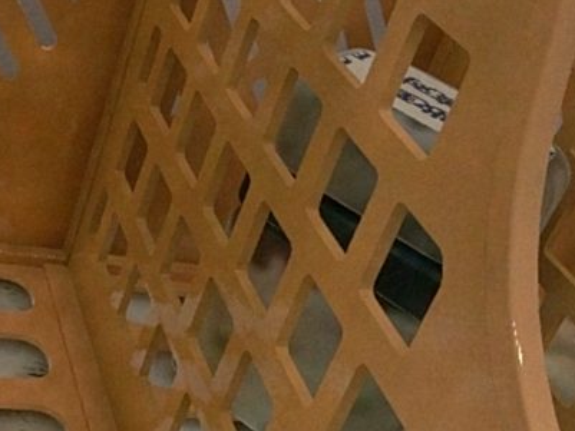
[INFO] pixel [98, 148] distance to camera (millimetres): 246
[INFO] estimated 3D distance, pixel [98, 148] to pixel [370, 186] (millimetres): 74
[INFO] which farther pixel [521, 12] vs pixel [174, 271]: pixel [174, 271]
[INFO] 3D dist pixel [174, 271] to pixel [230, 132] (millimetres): 95
